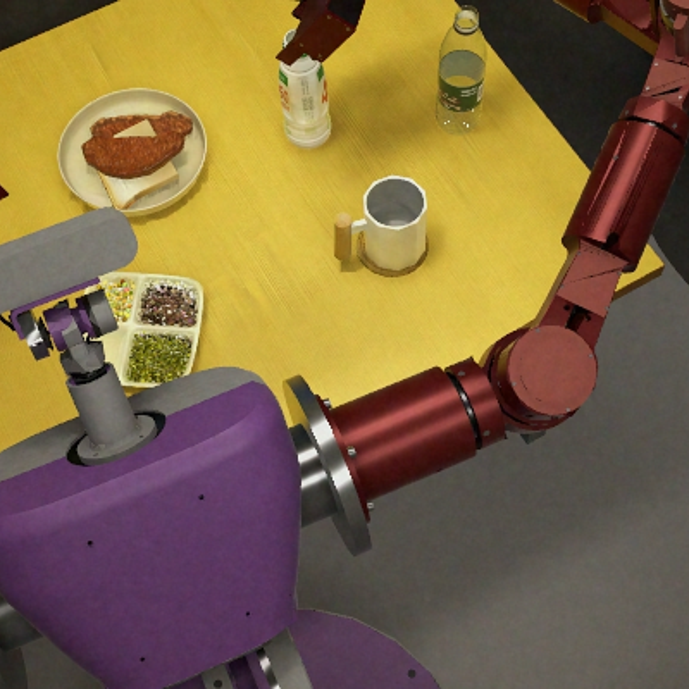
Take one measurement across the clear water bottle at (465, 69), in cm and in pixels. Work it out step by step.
True span ≈ 6.4 cm
Opposite edges: (437, 67), (485, 72)
Apparent span = √((485 − 437)² + (72 − 67)²) = 48 px
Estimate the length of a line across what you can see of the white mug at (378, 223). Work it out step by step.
True span ≈ 12.1 cm
Opposite edges: (334, 223), (427, 223)
Apparent span = 427 − 334 = 93 px
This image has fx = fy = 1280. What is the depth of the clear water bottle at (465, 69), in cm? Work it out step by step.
Distance = focal length × true span ÷ apparent span = 1280 × 6.4 ÷ 48 = 170.7 cm
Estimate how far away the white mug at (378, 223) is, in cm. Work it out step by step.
Distance = focal length × true span ÷ apparent span = 1280 × 12.1 ÷ 93 = 166.5 cm
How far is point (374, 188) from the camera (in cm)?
165.8
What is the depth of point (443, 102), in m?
1.758
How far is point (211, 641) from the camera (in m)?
1.114
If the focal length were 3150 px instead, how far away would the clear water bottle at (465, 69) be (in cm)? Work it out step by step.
Distance = focal length × true span ÷ apparent span = 3150 × 6.4 ÷ 48 = 420.0 cm
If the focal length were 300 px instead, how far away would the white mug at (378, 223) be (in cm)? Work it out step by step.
Distance = focal length × true span ÷ apparent span = 300 × 12.1 ÷ 93 = 39.0 cm
